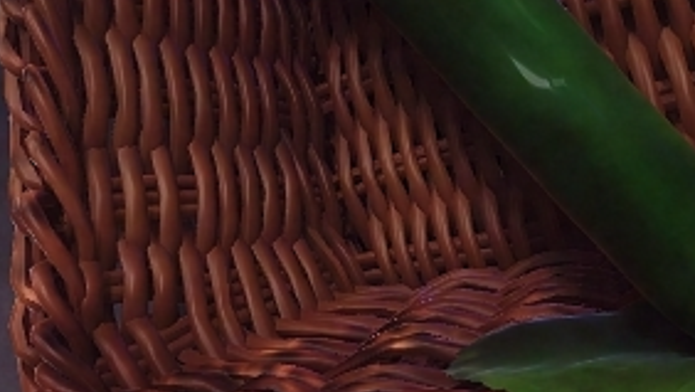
pixel column 442, row 203 depth estimate (cm): 11.8
camera distance pixel column 329, row 262 minus pixel column 577, row 112 (cm): 4.5
true distance pixel column 25, row 156 to pixel column 457, row 28 (cm): 7.5
pixel column 48, row 282 vs pixel column 617, row 314 closest: pixel column 617, row 314
pixel column 617, row 314 distance from pixel column 442, row 203 (cm): 5.4
